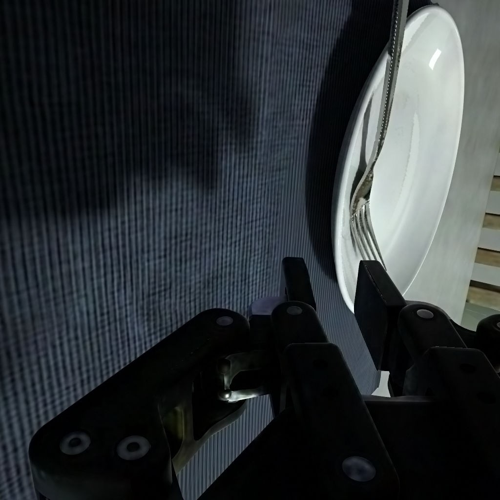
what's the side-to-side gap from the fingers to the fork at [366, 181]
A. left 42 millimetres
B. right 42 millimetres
B.
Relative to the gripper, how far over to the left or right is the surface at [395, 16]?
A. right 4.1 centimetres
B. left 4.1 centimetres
A.
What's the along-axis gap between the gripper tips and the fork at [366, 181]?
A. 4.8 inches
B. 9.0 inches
A.
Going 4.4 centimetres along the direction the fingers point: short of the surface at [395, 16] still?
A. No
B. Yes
B.
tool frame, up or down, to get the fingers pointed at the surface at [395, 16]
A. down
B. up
B.
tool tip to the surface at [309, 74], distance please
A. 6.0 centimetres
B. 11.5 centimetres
B.
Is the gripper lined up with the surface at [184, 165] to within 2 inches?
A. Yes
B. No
B.
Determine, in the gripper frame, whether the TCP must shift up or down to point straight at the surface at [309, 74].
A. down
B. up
B.
